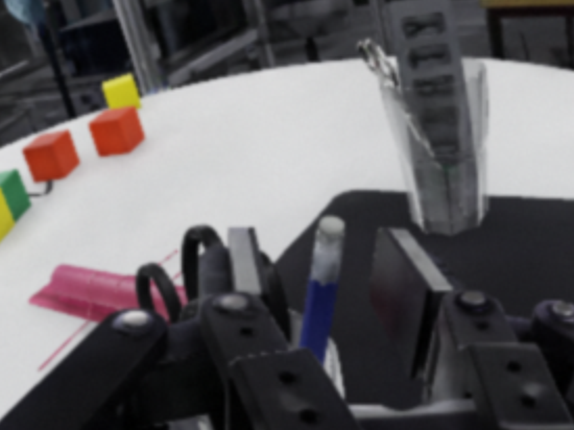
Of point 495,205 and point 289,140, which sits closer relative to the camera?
point 495,205

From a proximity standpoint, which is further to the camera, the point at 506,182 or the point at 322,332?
the point at 506,182

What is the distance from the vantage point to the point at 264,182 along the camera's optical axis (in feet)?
2.121

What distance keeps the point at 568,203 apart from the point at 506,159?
10.5 centimetres

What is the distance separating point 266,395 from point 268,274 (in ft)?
0.342

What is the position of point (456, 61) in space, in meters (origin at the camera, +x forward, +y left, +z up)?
(0.465, -0.126, 0.112)

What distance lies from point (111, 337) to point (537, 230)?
0.415m

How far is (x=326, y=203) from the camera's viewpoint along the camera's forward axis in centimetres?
57.8

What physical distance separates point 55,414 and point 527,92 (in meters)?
0.724

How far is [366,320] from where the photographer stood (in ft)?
1.352

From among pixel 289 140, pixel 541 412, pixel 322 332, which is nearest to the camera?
pixel 541 412

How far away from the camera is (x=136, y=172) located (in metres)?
0.753

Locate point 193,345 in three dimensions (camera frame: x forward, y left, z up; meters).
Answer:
(0.115, 0.017, -0.023)

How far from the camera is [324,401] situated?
0.283 feet

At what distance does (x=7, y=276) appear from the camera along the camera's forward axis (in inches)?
22.89

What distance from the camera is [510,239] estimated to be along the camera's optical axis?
46.0 centimetres

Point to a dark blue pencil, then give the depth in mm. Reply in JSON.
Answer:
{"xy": [324, 293], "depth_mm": 170}

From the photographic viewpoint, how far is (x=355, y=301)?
433mm
